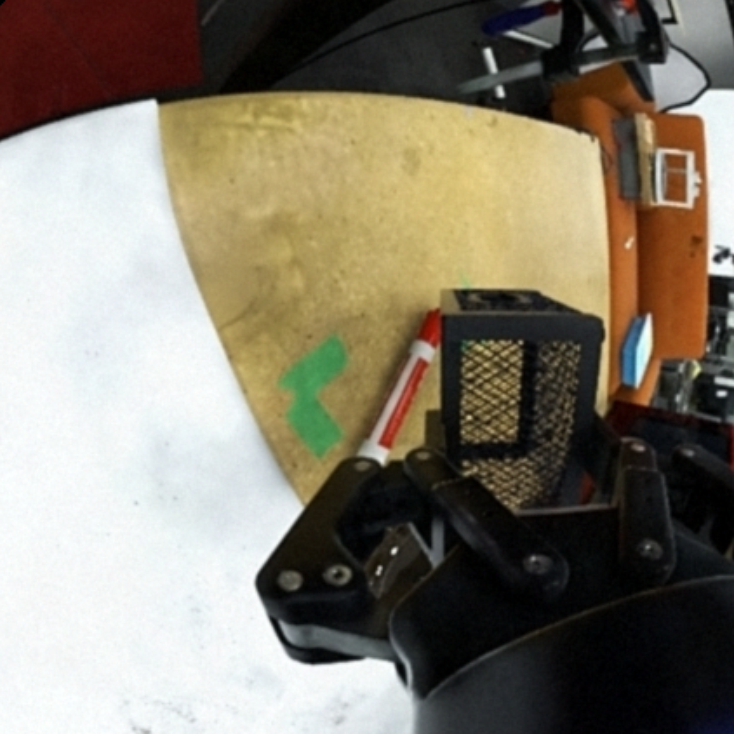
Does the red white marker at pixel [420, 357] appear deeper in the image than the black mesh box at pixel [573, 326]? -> Yes.
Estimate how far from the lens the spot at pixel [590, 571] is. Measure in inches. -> 2.6 inches.
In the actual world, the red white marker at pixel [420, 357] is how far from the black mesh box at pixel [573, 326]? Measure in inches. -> 5.5 inches.
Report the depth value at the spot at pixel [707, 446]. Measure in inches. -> 16.2 inches.
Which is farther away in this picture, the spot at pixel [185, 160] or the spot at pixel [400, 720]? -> The spot at pixel [400, 720].
